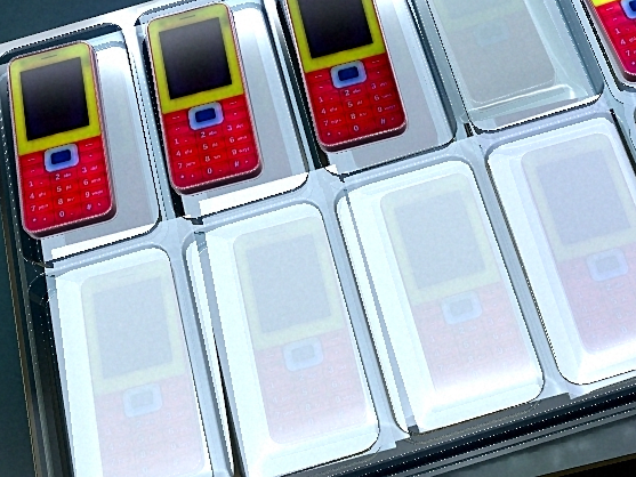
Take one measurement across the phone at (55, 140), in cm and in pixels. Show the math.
Real span: about 5.6 cm
Edges: (13, 146), (108, 133)
Span in the image = sqrt((108 - 13)^2 + (146 - 133)^2) = 96 px
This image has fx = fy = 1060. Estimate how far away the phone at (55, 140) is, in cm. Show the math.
Depth = focal length * real span / span in the image = 1060 * 5.6 / 96 = 61.8 cm
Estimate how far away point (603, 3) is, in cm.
63.1
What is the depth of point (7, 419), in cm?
59.6
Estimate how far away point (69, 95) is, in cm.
63.9
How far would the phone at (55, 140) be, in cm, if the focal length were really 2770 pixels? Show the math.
Depth = focal length * real span / span in the image = 2770 * 5.6 / 96 = 161.6 cm
